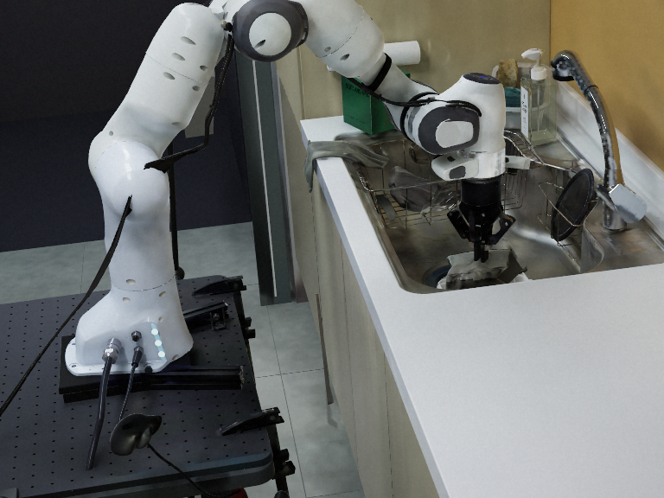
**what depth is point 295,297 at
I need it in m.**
4.01m

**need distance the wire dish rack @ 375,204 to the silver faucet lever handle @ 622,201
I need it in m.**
0.72m

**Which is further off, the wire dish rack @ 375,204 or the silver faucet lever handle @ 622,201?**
the wire dish rack

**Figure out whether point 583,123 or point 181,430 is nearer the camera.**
point 181,430

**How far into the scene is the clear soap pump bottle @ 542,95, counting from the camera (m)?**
2.71m

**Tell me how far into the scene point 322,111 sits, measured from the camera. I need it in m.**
2.99m

